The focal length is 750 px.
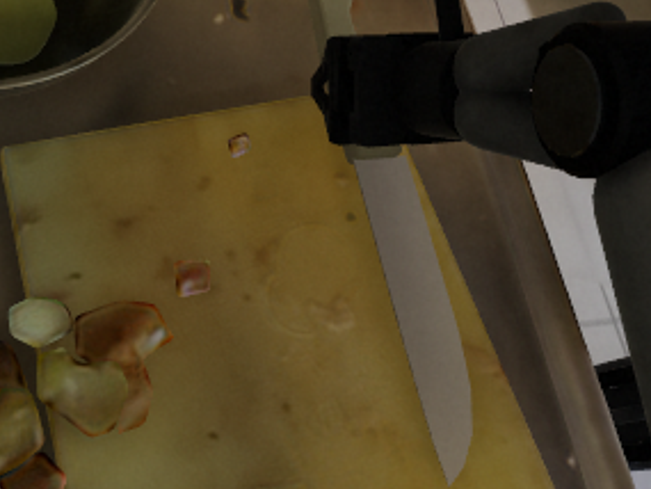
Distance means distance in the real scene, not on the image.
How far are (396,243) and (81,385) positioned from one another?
22.1cm

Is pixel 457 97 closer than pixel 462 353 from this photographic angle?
Yes

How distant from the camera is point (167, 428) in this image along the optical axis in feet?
1.424

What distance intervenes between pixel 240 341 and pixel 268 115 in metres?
0.160

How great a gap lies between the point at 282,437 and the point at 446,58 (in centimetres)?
23.5

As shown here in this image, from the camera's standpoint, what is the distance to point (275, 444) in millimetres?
455

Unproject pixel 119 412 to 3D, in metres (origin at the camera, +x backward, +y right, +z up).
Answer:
(-0.419, -0.113, -0.090)

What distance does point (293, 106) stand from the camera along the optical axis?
21.08 inches

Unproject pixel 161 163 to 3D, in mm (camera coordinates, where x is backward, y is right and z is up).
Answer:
(-482, -108, 53)

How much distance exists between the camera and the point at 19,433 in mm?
390

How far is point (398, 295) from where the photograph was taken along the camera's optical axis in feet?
1.654

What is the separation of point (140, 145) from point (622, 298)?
0.984 ft

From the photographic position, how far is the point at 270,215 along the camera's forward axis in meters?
0.500

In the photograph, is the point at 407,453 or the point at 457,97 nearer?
the point at 457,97

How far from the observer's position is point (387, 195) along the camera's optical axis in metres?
0.526

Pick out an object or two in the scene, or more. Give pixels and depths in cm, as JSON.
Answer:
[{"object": "yellow cutting board", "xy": [254, 382], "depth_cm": 46.2}, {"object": "kitchen knife", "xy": [423, 273], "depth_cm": 51.7}]

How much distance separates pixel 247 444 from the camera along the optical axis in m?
0.449
